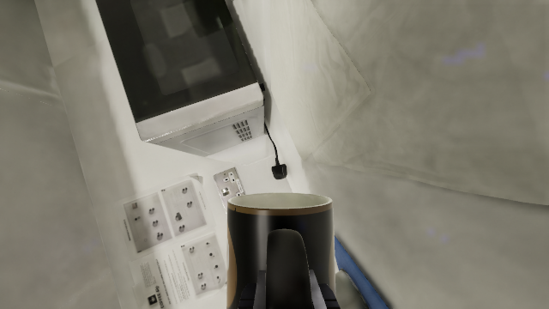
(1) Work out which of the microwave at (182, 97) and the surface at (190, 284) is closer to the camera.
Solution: Closer: the microwave at (182, 97)
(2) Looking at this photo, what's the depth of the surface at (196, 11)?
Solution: Around 0.321 metres.
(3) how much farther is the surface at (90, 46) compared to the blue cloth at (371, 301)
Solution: Estimated 0.413 metres.
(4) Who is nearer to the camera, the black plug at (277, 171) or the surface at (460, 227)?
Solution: Closer: the surface at (460, 227)
